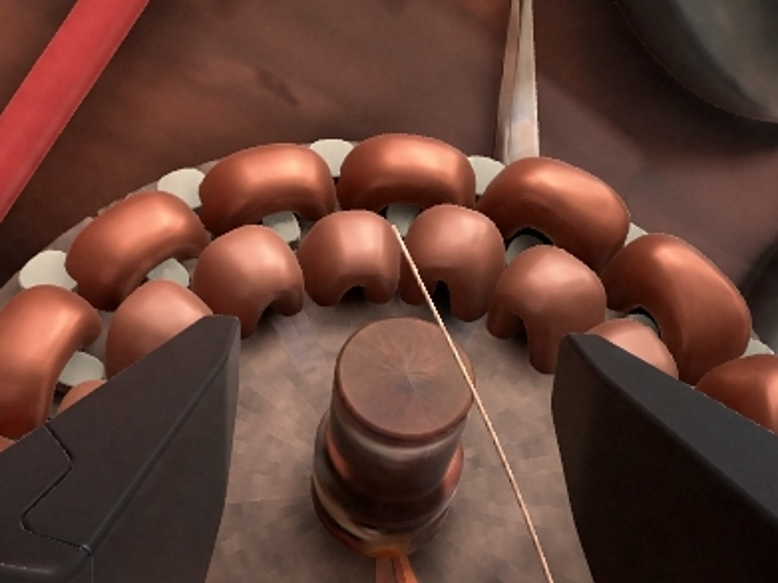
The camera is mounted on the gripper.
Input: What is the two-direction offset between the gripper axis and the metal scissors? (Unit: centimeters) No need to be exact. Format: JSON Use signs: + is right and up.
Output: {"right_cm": 3, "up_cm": 0}
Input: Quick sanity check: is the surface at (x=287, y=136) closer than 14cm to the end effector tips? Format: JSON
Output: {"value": true}
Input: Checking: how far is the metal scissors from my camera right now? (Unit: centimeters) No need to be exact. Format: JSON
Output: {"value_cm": 19}
